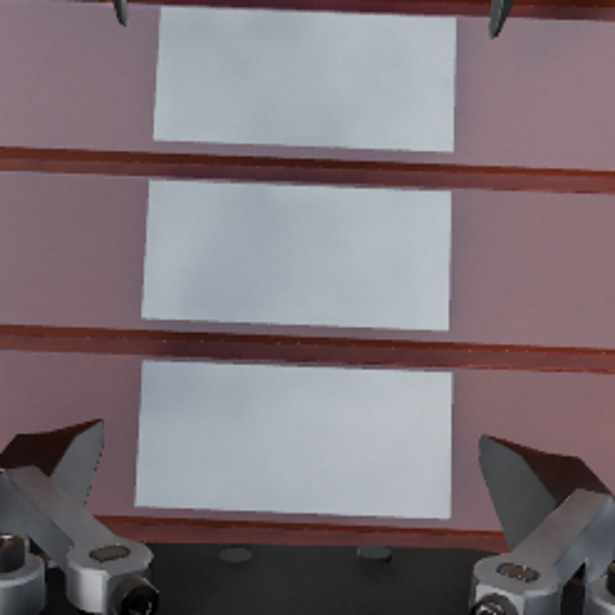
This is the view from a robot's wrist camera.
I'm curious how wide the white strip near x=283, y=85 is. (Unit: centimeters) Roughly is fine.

Approximately 4 cm.

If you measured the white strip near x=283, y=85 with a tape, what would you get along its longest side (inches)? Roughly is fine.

Approximately 3 in.

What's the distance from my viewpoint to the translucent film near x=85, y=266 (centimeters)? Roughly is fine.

Approximately 24 cm.

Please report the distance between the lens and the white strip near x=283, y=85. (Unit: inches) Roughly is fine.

Approximately 10 in.

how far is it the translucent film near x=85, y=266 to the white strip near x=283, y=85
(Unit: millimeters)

Approximately 68 mm.

